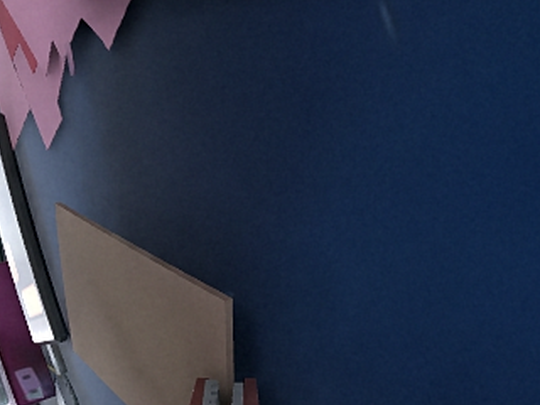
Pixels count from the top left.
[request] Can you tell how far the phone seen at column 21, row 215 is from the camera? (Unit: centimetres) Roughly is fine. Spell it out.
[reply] Thirty-four centimetres.
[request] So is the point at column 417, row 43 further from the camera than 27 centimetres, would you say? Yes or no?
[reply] No.
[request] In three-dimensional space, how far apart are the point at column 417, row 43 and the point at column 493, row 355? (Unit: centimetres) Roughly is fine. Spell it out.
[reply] Seven centimetres.
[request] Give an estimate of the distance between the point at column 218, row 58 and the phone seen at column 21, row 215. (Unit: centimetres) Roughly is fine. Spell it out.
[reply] Twenty-three centimetres.
